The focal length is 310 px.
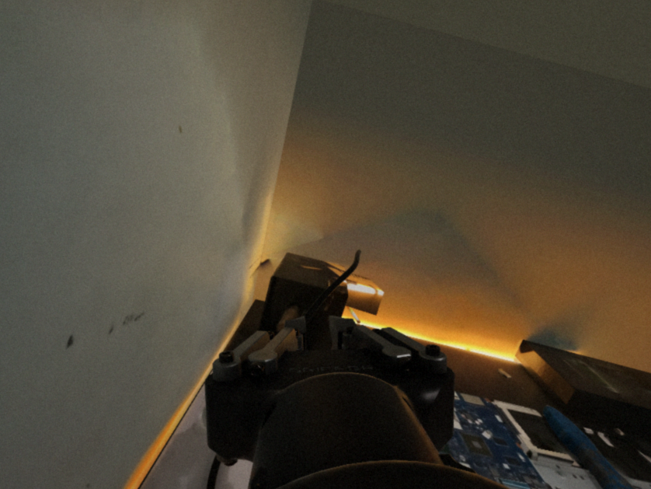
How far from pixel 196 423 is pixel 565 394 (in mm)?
499

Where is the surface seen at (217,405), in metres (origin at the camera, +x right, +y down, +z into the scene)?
(-0.037, 0.057, 0.102)

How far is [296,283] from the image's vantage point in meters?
0.38

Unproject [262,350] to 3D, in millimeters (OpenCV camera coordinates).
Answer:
(-25, 44, 121)

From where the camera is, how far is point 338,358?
128mm

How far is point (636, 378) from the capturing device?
51.2 cm

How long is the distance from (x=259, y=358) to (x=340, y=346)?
2.66 inches

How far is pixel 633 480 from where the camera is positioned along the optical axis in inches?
12.91

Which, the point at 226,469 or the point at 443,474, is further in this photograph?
the point at 226,469

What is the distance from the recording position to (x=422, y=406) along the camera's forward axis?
9.9cm

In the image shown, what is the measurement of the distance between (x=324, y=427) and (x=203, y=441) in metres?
0.25

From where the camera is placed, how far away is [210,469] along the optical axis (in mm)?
224

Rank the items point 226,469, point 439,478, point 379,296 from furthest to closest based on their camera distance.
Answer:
1. point 379,296
2. point 226,469
3. point 439,478

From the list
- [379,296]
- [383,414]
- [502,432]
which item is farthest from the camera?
[379,296]

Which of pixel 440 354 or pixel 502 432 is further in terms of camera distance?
pixel 502 432

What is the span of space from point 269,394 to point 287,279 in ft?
0.93

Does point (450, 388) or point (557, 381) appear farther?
point (557, 381)

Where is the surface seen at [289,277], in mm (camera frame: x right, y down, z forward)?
(-46, 49, 389)

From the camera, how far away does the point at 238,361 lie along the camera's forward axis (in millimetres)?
110

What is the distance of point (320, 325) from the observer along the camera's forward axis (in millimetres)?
390

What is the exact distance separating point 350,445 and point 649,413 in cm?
61.0

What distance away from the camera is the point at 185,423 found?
0.26m

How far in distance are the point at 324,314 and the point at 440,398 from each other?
0.947 ft
